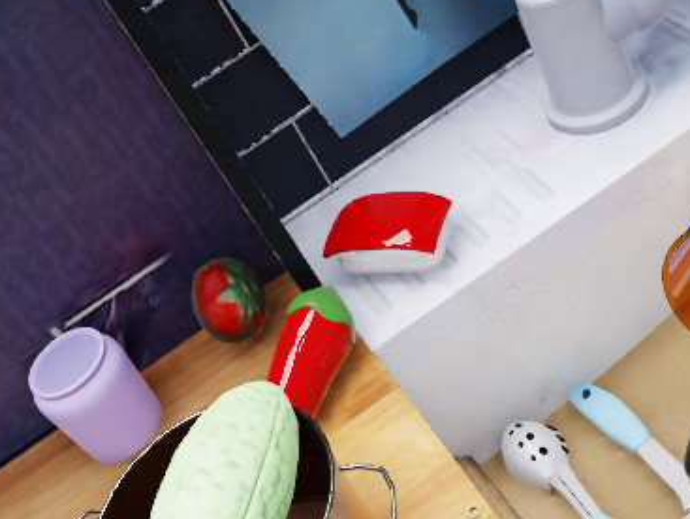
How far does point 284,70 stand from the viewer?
1.967ft

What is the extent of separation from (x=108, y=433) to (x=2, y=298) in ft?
0.262

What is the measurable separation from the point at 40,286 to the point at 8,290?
1.5 centimetres

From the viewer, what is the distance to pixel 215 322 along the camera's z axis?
1.861ft

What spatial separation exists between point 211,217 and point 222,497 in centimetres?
21.6

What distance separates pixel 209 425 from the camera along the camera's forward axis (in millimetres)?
415

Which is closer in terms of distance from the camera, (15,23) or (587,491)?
(15,23)

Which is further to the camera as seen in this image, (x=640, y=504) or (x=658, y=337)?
(x=658, y=337)

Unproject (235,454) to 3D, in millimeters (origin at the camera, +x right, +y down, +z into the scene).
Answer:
(-36, 64, 403)

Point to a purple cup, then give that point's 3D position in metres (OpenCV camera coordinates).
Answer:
(111,397), at (-0.106, 0.063, 0.549)

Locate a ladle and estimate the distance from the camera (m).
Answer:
(613,418), 0.577 m

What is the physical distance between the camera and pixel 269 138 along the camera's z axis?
621 mm

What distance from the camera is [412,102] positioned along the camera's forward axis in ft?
2.117

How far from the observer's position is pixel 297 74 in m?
0.598

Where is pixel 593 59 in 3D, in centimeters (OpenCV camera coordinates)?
(11.7, -9.4, 56.6)

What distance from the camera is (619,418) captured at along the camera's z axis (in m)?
0.575

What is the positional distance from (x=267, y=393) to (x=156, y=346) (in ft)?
0.620

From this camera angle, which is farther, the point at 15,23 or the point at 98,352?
the point at 98,352

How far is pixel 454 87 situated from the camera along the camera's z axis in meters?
0.651
